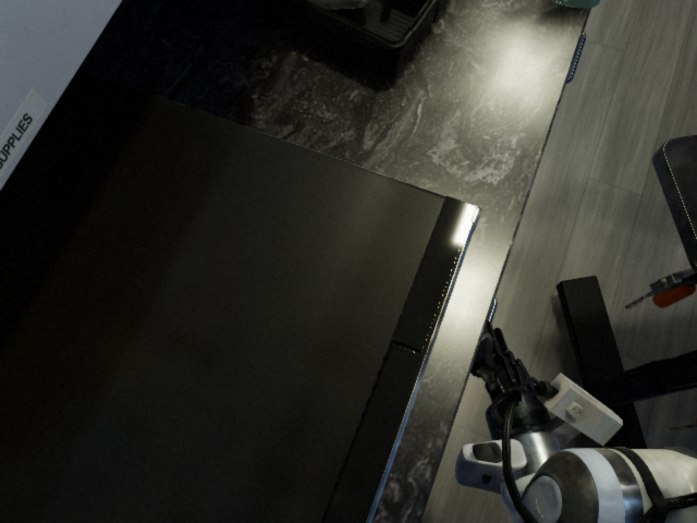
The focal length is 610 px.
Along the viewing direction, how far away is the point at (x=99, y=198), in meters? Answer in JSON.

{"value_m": 0.409}

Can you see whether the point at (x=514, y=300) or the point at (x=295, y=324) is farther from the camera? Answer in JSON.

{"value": "point at (x=514, y=300)"}

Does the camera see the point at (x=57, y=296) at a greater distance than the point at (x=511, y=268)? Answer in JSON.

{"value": false}

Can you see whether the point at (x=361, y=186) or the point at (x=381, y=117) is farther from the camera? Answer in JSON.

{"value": "point at (x=381, y=117)"}

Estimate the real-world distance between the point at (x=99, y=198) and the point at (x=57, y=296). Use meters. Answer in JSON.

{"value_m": 0.071}

